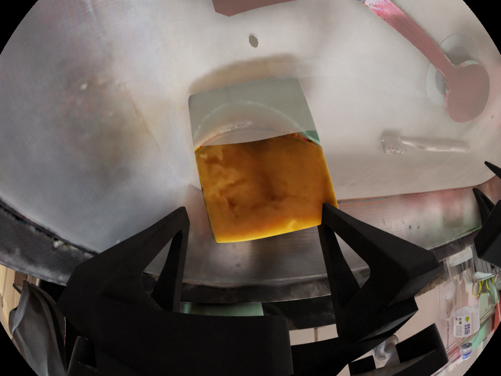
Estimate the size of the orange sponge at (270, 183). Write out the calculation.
Real span ≈ 7.5 cm
Edge pixels: (203, 197), (329, 172)
Apparent span = √((329 - 203)² + (197 - 172)²) = 128 px
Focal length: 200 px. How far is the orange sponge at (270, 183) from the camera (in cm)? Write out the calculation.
Depth = focal length × real span / apparent span = 200 × 7.5 / 128 = 11.7 cm
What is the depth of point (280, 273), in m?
0.167
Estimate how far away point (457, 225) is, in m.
0.161
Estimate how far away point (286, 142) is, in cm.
10.8
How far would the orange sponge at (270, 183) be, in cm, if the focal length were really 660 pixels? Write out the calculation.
Depth = focal length × real span / apparent span = 660 × 7.5 / 128 = 38.7 cm
